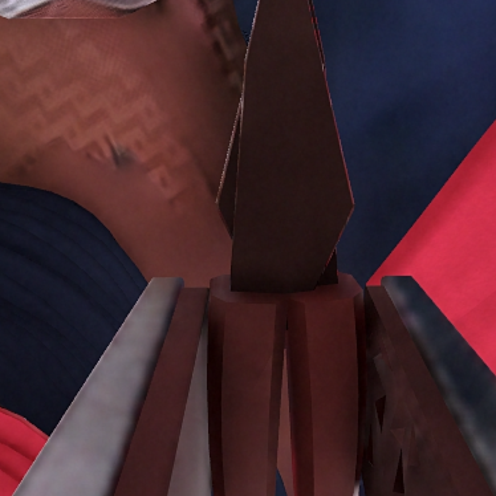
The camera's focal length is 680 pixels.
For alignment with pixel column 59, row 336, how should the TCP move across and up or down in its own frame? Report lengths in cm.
Left 10.9 centimetres, then down 10.8 centimetres
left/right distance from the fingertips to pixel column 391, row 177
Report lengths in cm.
Right 6.5 centimetres
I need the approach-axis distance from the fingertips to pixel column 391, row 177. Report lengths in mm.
276 millimetres
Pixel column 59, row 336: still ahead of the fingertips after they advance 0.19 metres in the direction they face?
Yes
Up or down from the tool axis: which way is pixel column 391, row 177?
Down
